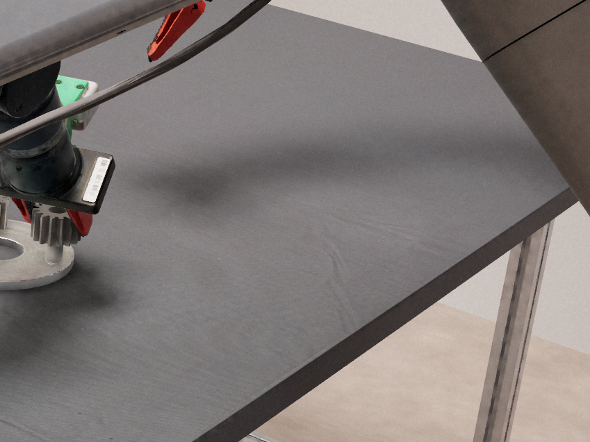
Tell me which of the spot at pixel <151, 203> and the spot at pixel <340, 91> sits nearer to the lens.

The spot at pixel <151, 203>.

how far away is the spot at pixel <151, 203> from the spot at pixel <568, 68>

0.65 m.

Depth-wise, which is further back, the spot at pixel <568, 68> or the spot at pixel <267, 102>?

The spot at pixel <267, 102>.

What's the distance between the spot at pixel <267, 102> and the spot at pixel <208, 405>?

0.77 m.

Please tell me whether the spot at pixel <284, 164> or the spot at pixel <111, 390> is farther from the camera.

The spot at pixel <284, 164>.

Depth to the spot at pixel <208, 405>, please.

1.18 m.

How much distance lies between the spot at pixel <340, 91> and the spot at pixel <111, 390>, point to point?

0.87 m.

